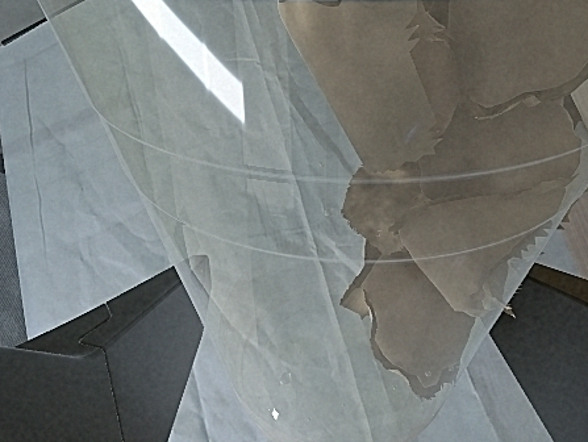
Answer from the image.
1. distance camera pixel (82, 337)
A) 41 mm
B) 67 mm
B
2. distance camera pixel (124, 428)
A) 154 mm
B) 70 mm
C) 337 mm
B
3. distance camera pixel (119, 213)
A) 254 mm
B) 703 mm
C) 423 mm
B
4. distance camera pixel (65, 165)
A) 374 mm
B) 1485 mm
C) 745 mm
C
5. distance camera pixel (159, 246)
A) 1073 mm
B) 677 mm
B
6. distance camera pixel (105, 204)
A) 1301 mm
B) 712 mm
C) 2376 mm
B
